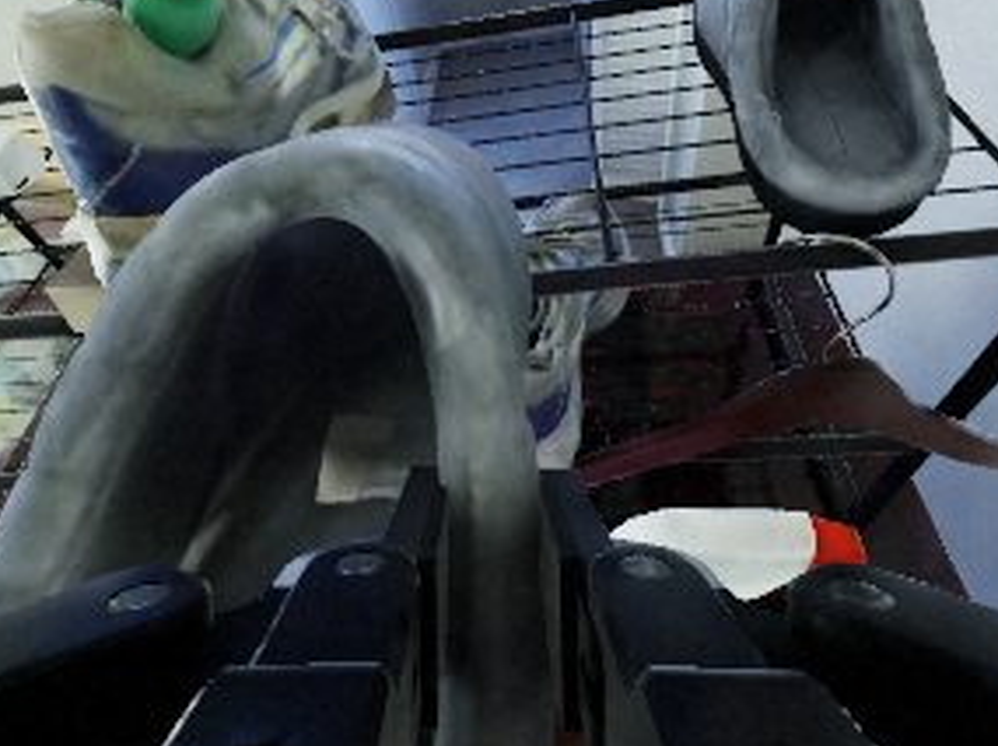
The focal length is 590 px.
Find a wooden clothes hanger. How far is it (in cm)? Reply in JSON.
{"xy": [793, 401], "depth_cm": 30.9}
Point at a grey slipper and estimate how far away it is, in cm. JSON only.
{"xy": [796, 5], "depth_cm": 36.1}
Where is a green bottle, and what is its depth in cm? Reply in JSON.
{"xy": [173, 43], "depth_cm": 22.0}
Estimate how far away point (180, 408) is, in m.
0.127
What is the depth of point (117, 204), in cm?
22.4
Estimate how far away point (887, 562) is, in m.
0.462
